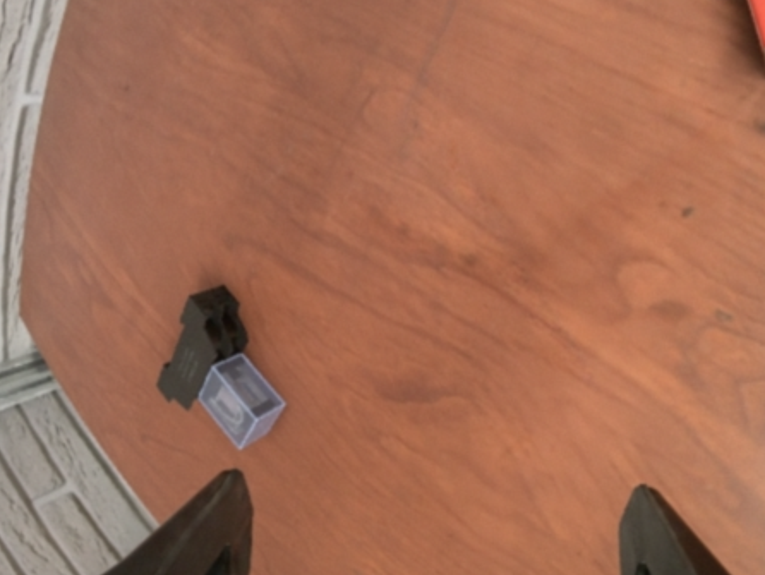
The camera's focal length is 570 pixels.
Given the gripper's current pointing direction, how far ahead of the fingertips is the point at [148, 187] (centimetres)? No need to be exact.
About 20 centimeters.

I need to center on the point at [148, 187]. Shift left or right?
Left.

